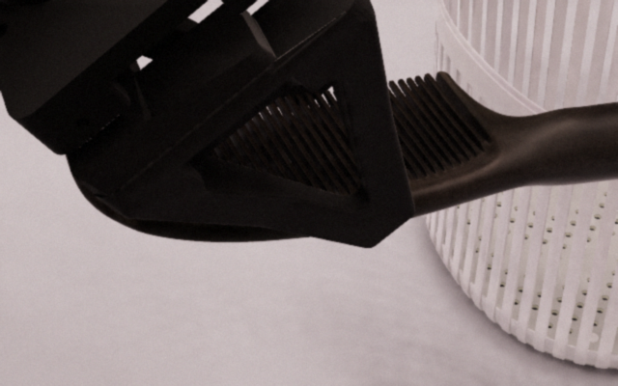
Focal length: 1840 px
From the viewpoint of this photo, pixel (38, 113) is 35.0 cm away.
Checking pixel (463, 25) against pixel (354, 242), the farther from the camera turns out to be pixel (463, 25).
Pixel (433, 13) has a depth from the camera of 74.9 cm.
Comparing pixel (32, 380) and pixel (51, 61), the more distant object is pixel (32, 380).
